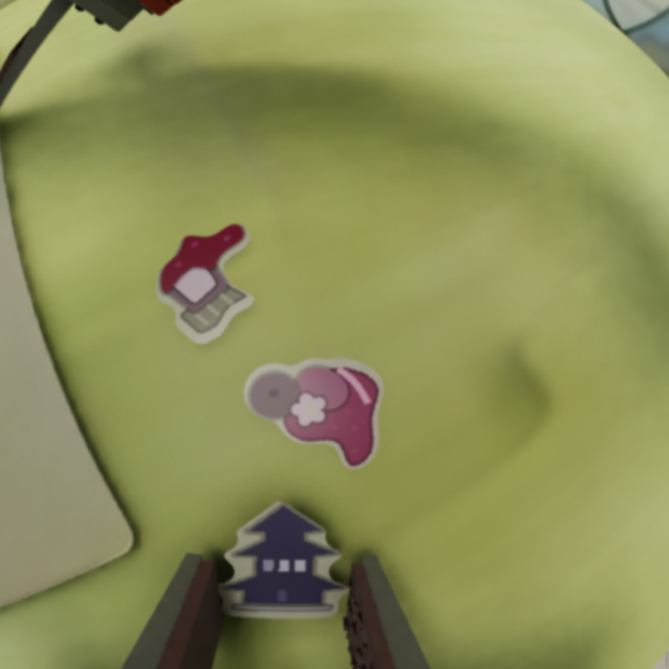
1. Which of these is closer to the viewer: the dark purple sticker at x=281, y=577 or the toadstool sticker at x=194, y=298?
Between the dark purple sticker at x=281, y=577 and the toadstool sticker at x=194, y=298, the one closer to the camera is the dark purple sticker.
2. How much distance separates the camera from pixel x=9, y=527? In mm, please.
Pixel x=9, y=527 sits 63 millimeters from the camera.
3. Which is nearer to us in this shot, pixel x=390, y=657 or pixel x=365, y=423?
In the comparison between pixel x=390, y=657 and pixel x=365, y=423, the closer to the camera is pixel x=390, y=657.
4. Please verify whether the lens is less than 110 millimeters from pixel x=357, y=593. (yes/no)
yes
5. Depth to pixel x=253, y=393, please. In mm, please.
The depth of pixel x=253, y=393 is 87 millimeters.
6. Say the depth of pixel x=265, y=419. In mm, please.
The camera depth at pixel x=265, y=419 is 85 millimeters.
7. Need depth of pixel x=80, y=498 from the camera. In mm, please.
Measured from the camera, pixel x=80, y=498 is 70 millimeters away.
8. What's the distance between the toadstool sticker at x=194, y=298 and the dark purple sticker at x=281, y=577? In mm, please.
The straight-line distance between the toadstool sticker at x=194, y=298 and the dark purple sticker at x=281, y=577 is 70 millimeters.
